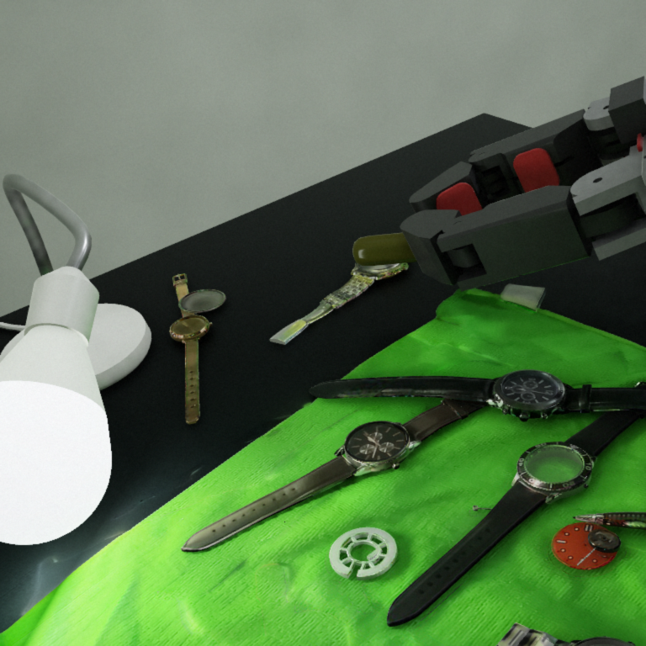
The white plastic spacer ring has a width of 37 mm.
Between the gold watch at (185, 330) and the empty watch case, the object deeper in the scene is the gold watch.
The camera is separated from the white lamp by 520 mm.
